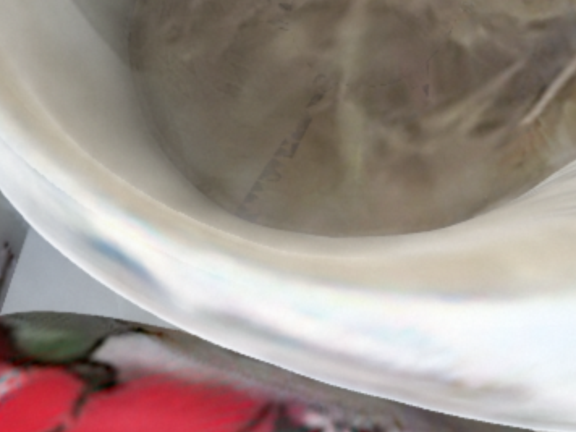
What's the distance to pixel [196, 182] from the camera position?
~7.5 inches
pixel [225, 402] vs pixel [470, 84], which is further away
Pixel [470, 84]
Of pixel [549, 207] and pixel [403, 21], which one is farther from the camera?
Pixel [403, 21]
